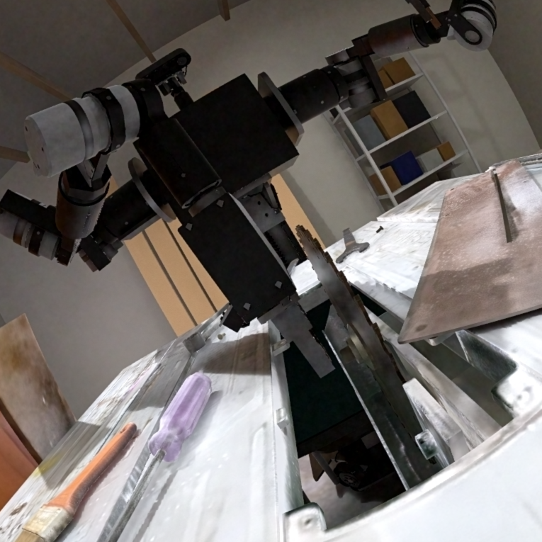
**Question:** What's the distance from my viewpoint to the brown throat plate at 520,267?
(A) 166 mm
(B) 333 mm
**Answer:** (A) 166 mm

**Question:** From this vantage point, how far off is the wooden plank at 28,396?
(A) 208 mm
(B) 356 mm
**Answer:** (B) 356 mm

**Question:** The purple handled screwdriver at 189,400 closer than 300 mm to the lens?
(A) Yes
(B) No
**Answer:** (A) Yes

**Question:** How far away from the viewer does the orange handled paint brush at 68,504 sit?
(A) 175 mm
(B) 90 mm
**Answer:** (A) 175 mm

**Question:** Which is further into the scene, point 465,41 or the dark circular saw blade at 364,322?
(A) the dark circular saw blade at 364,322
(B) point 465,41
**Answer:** (B) point 465,41

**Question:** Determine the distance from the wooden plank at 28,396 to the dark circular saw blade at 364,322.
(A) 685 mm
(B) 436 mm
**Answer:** (B) 436 mm

